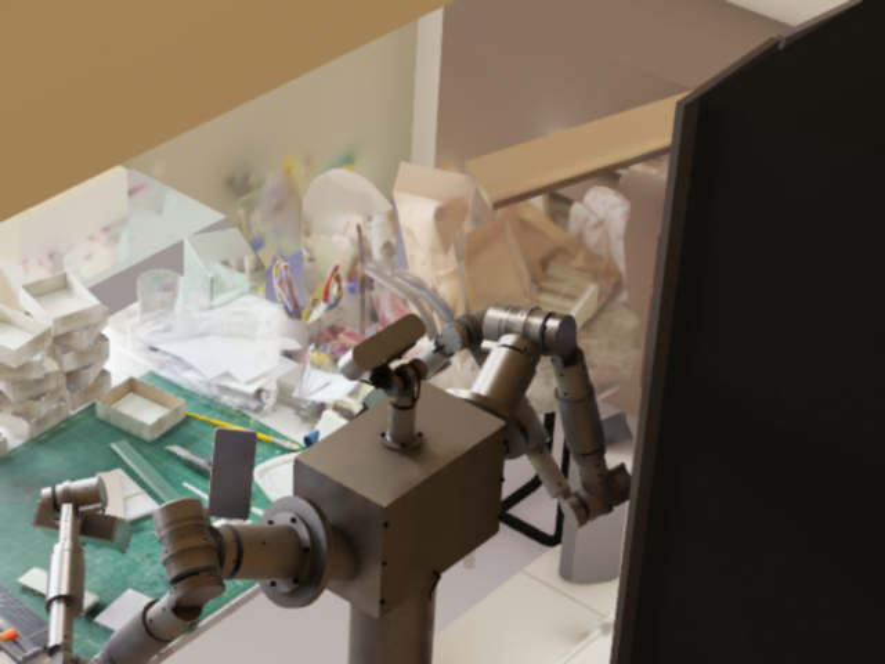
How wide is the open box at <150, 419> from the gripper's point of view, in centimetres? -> That'd be about 15 centimeters.
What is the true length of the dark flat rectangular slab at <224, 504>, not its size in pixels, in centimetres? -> 16 centimeters end to end.
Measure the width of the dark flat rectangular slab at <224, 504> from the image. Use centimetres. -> Around 7 centimeters, I'd say.
